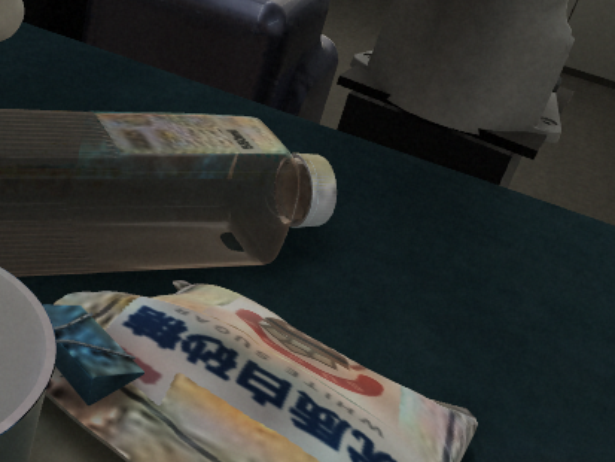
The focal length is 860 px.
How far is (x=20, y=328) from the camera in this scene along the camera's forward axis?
0.208 m

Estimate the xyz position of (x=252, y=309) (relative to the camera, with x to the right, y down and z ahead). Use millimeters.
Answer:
(-22, 31, 340)

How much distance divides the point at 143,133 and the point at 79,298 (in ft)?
0.451

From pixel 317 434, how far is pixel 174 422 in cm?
4.5

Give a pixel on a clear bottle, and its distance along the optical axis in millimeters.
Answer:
(177, 190), 390 millimeters

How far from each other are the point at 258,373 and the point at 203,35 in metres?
0.583

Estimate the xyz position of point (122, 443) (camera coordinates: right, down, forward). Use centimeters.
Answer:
(-5.1, 5.8, 22.9)

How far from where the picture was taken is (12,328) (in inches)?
8.30

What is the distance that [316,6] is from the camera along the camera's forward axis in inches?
35.15

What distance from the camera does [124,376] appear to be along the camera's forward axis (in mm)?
239

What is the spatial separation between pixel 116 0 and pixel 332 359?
58.8 cm

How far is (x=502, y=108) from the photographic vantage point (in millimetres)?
713

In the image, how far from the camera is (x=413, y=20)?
28.37 inches

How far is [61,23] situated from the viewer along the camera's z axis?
92.4cm

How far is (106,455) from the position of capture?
0.789ft
